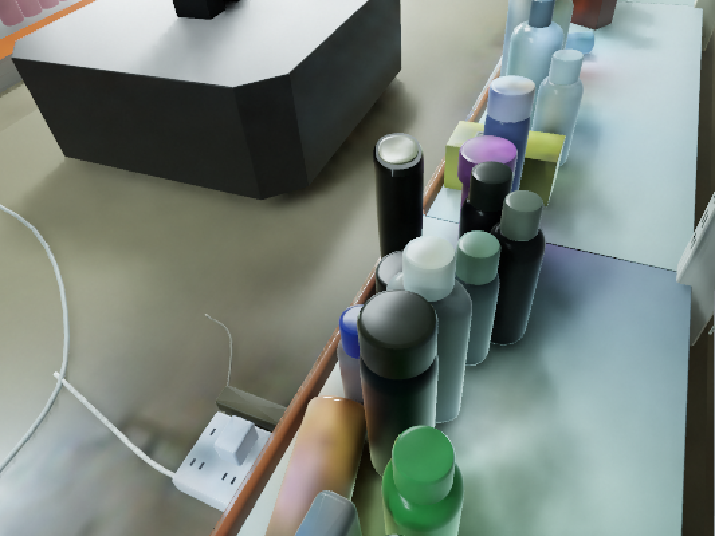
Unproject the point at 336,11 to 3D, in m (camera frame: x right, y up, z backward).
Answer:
(-0.039, 0.470, -0.958)

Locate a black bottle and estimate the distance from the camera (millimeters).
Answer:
[400, 160], 502 millimeters

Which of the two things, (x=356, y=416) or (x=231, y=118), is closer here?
(x=356, y=416)

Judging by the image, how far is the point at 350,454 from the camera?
47.1 cm

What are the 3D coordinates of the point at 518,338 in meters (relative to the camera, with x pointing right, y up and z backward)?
(0.176, -0.077, -0.578)

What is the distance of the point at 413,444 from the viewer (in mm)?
336

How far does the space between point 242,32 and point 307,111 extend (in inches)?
8.07

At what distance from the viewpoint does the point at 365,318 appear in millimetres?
356

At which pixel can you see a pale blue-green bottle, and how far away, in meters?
(557, 102), 0.729 meters

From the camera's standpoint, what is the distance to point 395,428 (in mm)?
404

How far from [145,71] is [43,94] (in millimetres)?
274

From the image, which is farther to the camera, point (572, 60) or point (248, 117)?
point (248, 117)

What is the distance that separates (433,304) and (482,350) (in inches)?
6.90

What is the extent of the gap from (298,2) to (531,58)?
49.9 centimetres

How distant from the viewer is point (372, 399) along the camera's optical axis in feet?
1.283

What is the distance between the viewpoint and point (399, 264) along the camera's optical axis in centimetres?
50.2

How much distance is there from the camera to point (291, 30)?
0.912m

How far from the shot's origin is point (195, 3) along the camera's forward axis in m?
0.970

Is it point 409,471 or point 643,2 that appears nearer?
point 409,471
